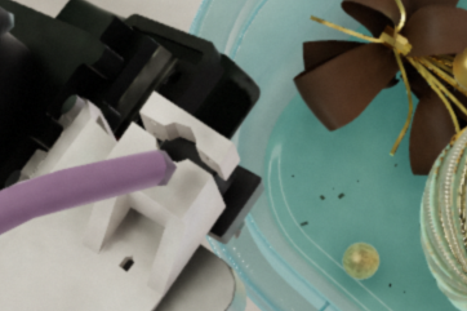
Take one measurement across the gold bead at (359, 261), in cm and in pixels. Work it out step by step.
Physical size ≈ 1.3 cm
Endpoints: (341, 261), (379, 261)
Apparent size = 379 − 341 = 38 px
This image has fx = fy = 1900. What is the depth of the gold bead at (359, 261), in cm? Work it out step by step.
Distance = focal length × physical size ÷ apparent size = 1900 × 1.3 ÷ 38 = 65.0 cm
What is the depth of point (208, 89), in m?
0.427
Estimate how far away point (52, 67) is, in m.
0.435
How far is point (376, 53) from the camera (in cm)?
66.0
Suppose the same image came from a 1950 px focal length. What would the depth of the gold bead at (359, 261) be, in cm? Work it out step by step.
Distance = focal length × physical size ÷ apparent size = 1950 × 1.3 ÷ 38 = 66.7 cm
